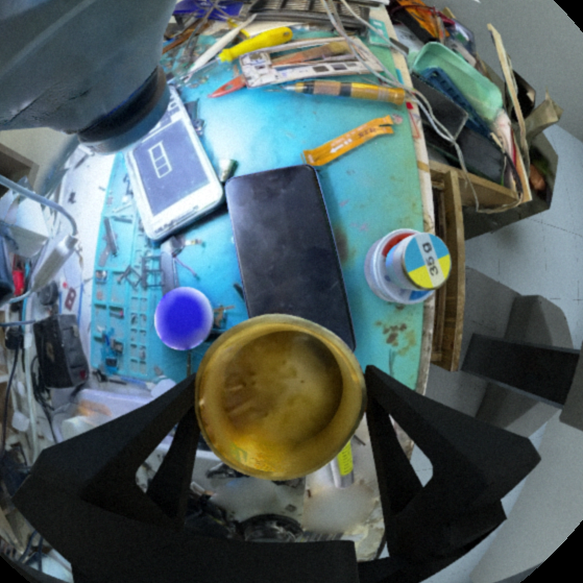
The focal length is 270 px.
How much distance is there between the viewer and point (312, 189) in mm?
206

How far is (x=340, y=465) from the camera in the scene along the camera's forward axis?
192 millimetres

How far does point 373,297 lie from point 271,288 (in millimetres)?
84

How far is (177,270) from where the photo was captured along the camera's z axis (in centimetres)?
21.5

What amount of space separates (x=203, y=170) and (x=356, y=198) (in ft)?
0.43

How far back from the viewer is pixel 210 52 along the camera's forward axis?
0.677ft

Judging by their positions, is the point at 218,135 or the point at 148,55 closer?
the point at 148,55

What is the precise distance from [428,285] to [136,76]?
190mm

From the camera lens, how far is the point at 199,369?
9.9 centimetres

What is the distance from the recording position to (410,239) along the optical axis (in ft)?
0.50

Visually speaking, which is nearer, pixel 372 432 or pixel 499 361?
pixel 372 432

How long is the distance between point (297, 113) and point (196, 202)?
0.430 ft

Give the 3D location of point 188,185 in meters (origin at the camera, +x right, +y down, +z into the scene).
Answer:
(-0.086, -0.089, 0.202)

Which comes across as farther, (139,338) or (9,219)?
(139,338)

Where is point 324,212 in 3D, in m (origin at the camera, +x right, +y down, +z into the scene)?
(0.027, -0.062, 0.206)

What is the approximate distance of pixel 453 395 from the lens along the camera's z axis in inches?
27.77

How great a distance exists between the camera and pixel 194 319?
0.631 ft
